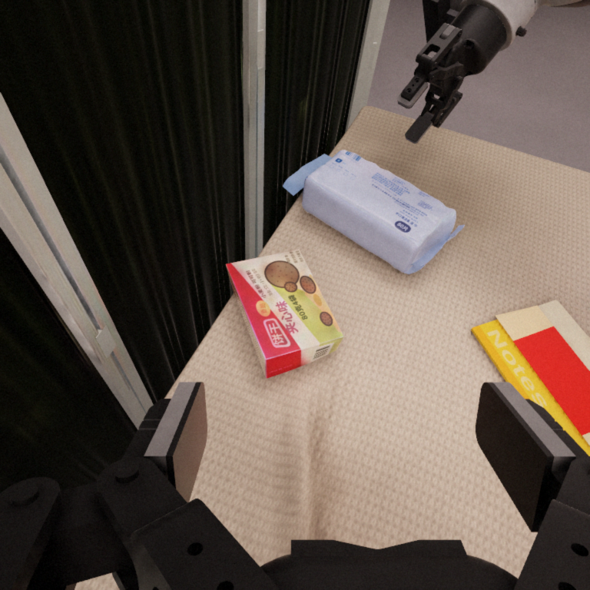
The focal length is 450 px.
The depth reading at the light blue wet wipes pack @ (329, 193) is 0.659 meters.
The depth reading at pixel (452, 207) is 0.756 meters.
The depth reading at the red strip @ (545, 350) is 0.595 meters.
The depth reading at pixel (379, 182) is 0.673 meters.
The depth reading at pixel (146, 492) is 0.091 meters.
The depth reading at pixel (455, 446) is 0.524 meters.
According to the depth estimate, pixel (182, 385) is 0.134 meters from the camera.
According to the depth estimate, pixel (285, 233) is 0.693 meters from the camera.
